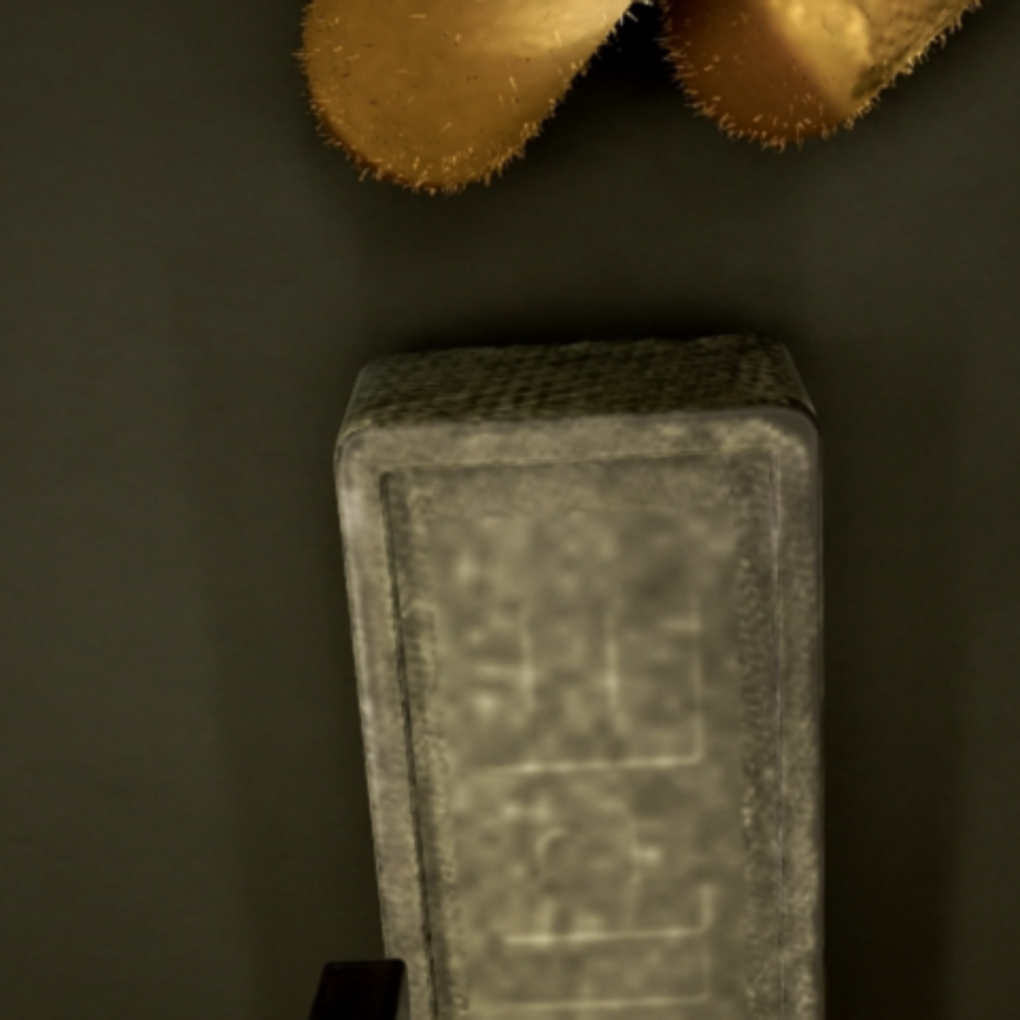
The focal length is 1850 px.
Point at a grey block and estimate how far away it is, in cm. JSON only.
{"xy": [555, 596], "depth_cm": 19.6}
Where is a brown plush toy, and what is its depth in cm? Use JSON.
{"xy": [398, 103], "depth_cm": 17.6}
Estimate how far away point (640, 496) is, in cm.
19.2
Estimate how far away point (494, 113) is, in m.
0.175
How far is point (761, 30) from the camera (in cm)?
17.9
